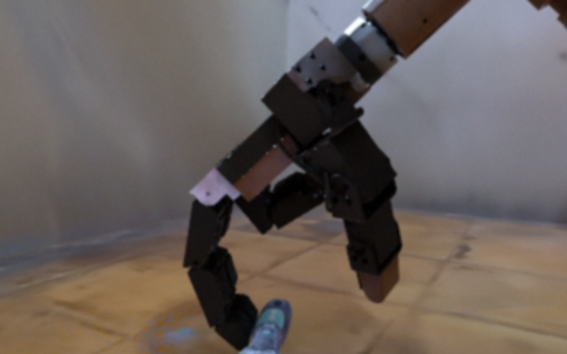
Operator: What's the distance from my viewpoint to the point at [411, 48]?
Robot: 31.1 centimetres.
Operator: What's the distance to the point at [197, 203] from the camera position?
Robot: 31.5 centimetres.
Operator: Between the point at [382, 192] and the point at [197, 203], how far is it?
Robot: 13.5 centimetres.
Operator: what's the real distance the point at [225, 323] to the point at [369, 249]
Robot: 14.7 centimetres.
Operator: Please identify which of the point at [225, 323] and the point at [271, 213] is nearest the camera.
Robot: The point at [225, 323].
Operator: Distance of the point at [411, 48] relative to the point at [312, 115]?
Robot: 11.6 centimetres.
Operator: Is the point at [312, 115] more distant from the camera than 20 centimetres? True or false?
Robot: True.
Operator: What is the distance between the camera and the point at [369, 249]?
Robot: 26.0 centimetres.
